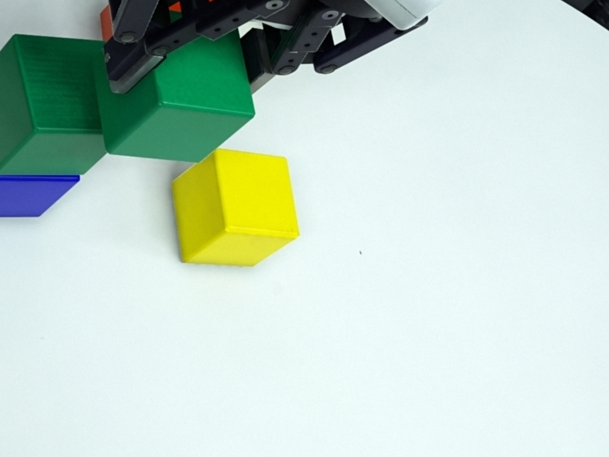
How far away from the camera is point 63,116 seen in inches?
22.27

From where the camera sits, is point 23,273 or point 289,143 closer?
point 23,273

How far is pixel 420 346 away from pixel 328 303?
73 millimetres

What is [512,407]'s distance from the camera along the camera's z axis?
81.5 centimetres

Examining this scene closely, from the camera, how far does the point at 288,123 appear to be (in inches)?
31.16

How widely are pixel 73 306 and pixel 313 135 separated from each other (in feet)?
0.724

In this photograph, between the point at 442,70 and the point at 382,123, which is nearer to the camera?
the point at 382,123

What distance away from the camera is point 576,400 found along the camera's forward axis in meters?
0.855

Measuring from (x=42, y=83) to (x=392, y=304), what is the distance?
0.995 feet

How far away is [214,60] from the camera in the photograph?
1.782 feet

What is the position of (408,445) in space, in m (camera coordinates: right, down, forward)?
(0.062, 0.131, 0.749)

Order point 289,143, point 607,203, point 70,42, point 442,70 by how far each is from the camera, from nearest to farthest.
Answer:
point 70,42
point 289,143
point 442,70
point 607,203

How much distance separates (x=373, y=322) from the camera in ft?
2.526

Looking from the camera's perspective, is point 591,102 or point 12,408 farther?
point 591,102

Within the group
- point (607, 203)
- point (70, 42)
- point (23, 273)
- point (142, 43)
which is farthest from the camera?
point (607, 203)

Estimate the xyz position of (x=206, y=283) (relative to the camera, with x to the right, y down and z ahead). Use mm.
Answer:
(-56, 31, 706)

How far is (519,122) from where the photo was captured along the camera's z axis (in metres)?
0.935

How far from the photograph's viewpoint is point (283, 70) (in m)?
0.541

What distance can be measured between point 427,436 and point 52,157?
306mm

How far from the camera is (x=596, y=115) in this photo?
999 mm

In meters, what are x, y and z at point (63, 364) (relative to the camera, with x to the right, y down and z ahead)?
(-0.122, 0.069, 0.634)

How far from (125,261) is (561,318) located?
346mm

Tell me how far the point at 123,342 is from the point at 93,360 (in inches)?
0.83
